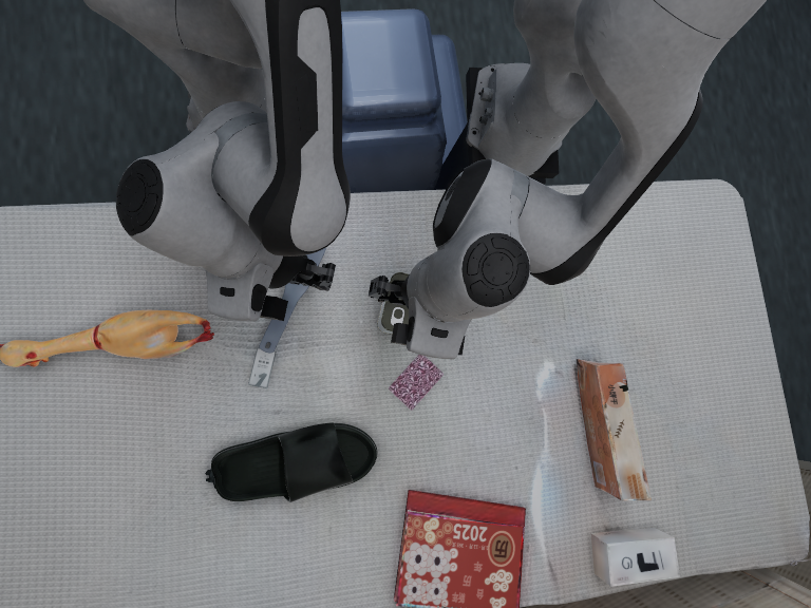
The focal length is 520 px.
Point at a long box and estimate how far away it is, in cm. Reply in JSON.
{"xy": [602, 391], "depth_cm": 89.1}
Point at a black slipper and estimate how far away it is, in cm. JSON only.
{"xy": [290, 475], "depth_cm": 79.9}
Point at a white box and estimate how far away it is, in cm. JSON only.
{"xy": [633, 558], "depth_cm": 89.6}
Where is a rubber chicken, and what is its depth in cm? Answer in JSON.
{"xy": [125, 342], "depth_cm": 79.8}
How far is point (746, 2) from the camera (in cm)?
34.0
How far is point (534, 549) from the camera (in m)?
0.93
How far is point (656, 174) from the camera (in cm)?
47.5
